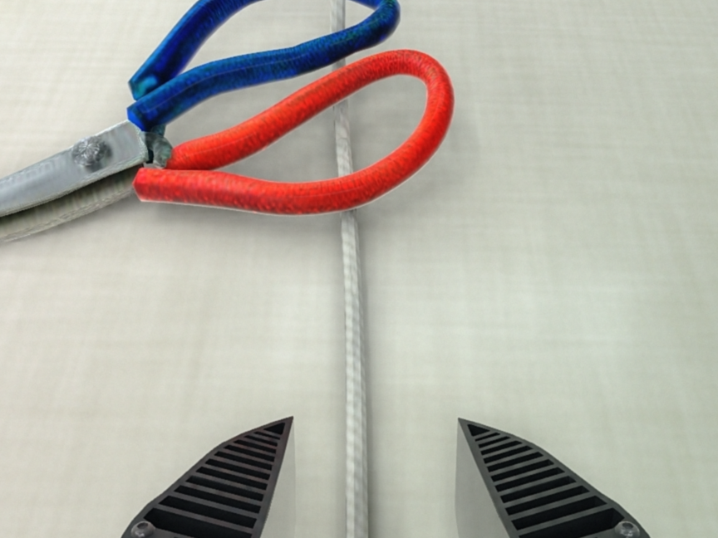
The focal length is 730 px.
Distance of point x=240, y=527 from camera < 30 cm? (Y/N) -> Y
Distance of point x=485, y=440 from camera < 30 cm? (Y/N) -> Y
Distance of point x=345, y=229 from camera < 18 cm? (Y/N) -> N
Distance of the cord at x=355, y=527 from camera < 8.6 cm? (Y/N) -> N
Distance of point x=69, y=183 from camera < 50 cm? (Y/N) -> Y
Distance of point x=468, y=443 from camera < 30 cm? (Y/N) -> Y
